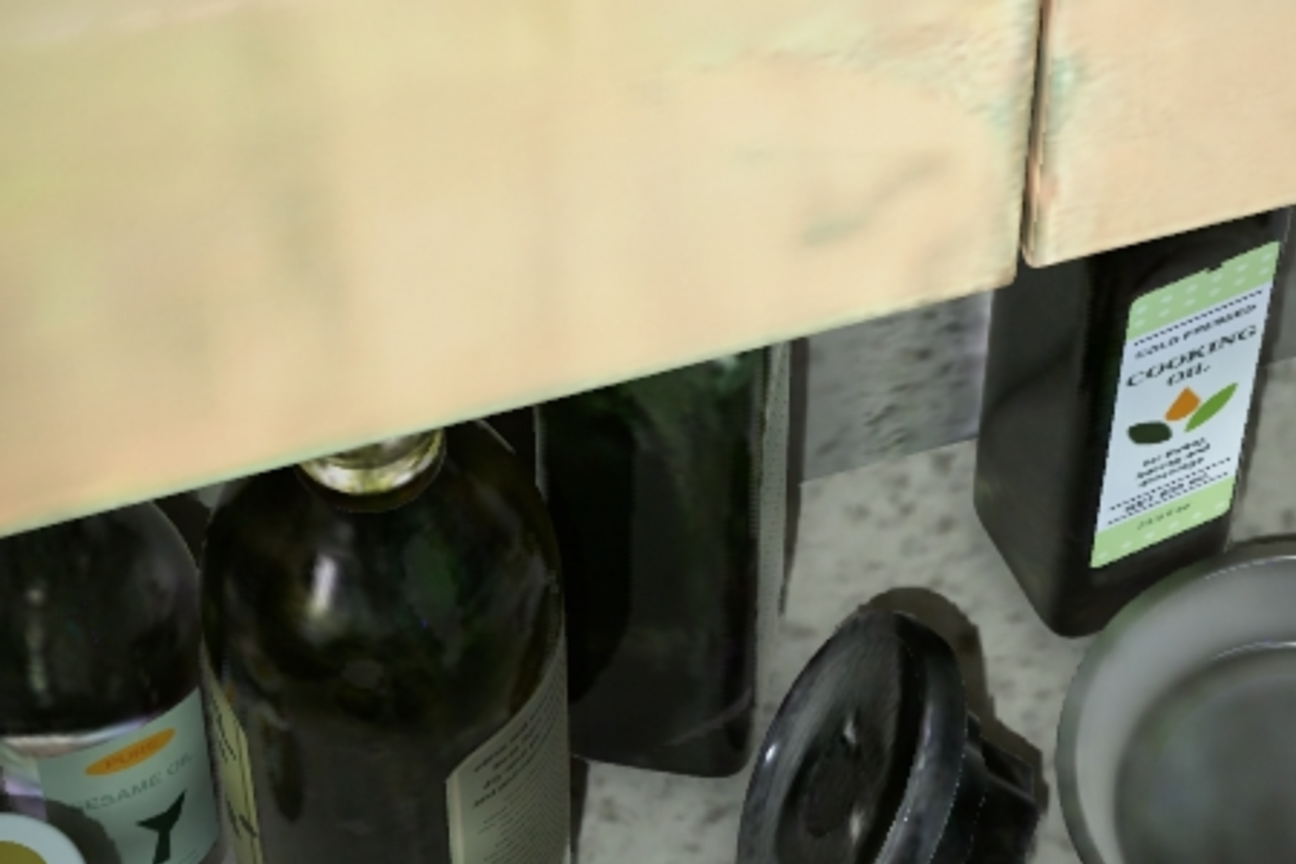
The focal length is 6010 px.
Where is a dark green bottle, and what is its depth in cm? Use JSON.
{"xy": [401, 663], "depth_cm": 135.6}
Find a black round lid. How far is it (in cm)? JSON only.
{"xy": [833, 851], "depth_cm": 149.6}
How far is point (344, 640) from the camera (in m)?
1.351
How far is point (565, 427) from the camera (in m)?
1.413
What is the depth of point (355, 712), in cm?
136.7
